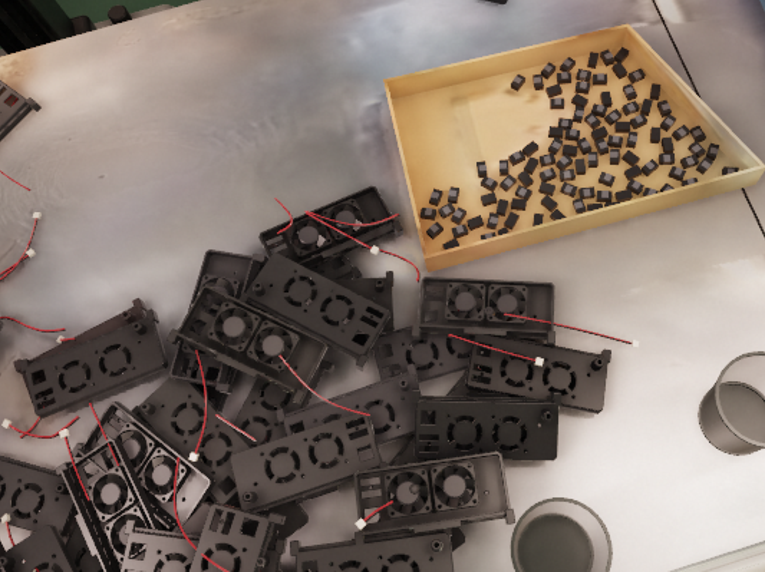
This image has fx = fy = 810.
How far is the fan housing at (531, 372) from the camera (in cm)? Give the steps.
Actual span ≈ 13.7 cm
Endpoints: (468, 364), (605, 382)
Span in pixels = sqrt((605 - 468)^2 + (382 - 364)^2) = 138 px
Distance from the camera = focal length * actual span / span in pixels = 810 * 13.7 / 138 = 80.4 cm
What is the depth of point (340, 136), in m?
0.937
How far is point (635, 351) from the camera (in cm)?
83.1
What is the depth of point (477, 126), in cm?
92.6
